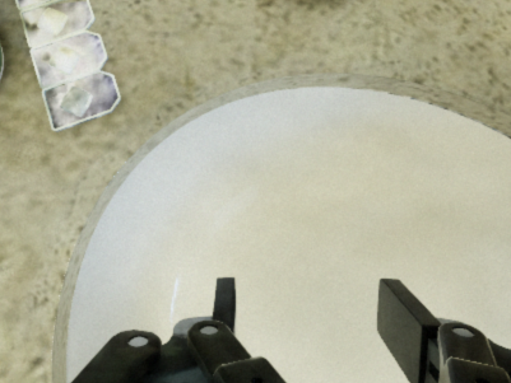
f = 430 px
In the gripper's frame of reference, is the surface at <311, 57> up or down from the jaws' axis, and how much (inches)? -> up: 4.1 inches
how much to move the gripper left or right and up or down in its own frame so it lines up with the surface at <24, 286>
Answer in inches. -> left: 5.6 inches; down: 1.0 inches
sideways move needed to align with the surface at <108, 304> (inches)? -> left: 4.4 inches
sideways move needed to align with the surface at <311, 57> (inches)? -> right: 0.8 inches
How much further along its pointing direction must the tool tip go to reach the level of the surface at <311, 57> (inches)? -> approximately 4.4 inches
